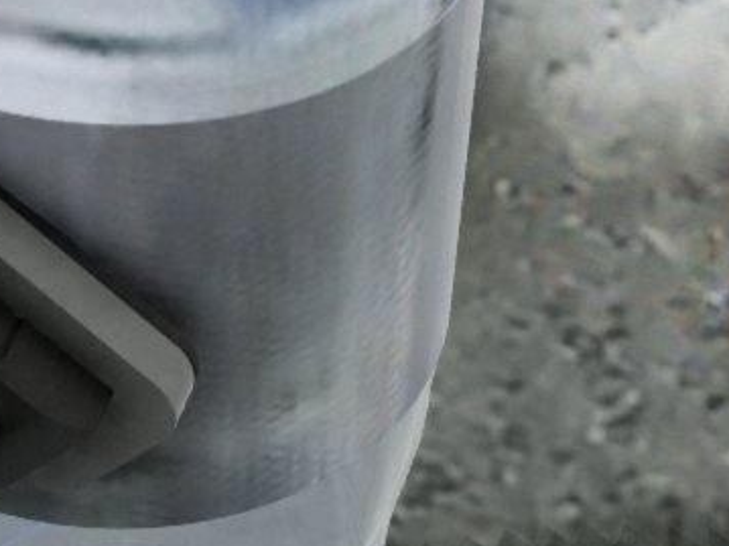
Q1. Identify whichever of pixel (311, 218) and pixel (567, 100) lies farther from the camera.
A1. pixel (567, 100)

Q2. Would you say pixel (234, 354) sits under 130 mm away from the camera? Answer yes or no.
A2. No

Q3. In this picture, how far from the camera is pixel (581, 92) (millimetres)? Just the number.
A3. 555

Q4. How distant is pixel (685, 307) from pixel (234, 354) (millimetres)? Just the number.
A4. 271

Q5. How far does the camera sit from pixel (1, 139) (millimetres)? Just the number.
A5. 235

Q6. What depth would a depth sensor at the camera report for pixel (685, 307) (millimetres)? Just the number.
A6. 516

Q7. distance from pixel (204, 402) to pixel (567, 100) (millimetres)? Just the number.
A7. 303

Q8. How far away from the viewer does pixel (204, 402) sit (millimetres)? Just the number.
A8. 258

